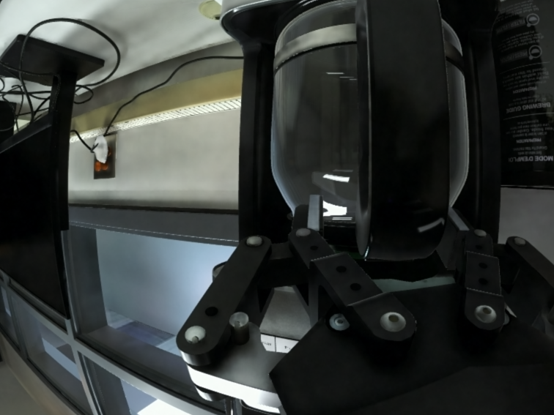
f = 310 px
The direct distance between the spot at pixel 505,344 and the computer monitor at 41,167 works out to 23.3 inches.
Relative to the camera, the computer monitor at 41,167 sits at a depth of 16.6 inches.
The camera's distance to the spot at pixel 196,330 comes out to 3.0 inches.
Weighing the spot at pixel 367,320 against the spot at pixel 199,223 for camera distance, the nearer is the spot at pixel 367,320.
Relative to the camera, the glass coffee carafe at 366,66 sits at a depth of 6.0 inches.
The spot at pixel 204,380 appears at a camera distance of 3.0 inches.
The spot at pixel 204,380 and the glass coffee carafe at 366,66 sit about 6.3 inches from each other.
The spot at pixel 505,344 is at a depth of 2.4 inches.
